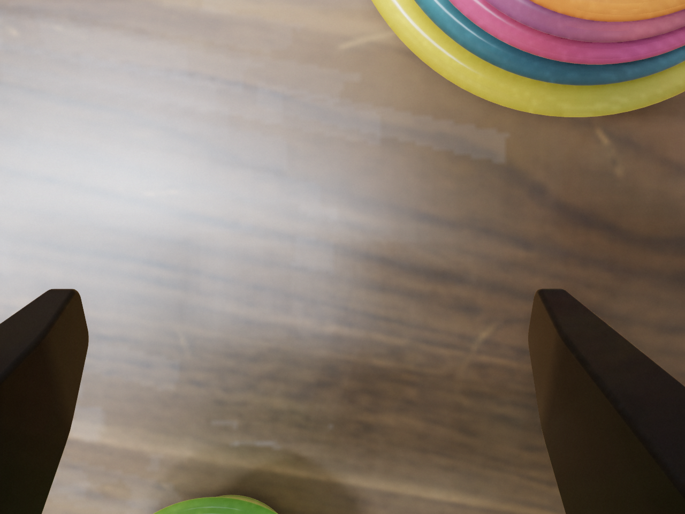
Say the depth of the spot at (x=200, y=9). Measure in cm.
around 19.1 centimetres
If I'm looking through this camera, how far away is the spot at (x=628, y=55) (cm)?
around 13.6 centimetres
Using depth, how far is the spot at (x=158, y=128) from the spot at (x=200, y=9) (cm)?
around 2.9 centimetres
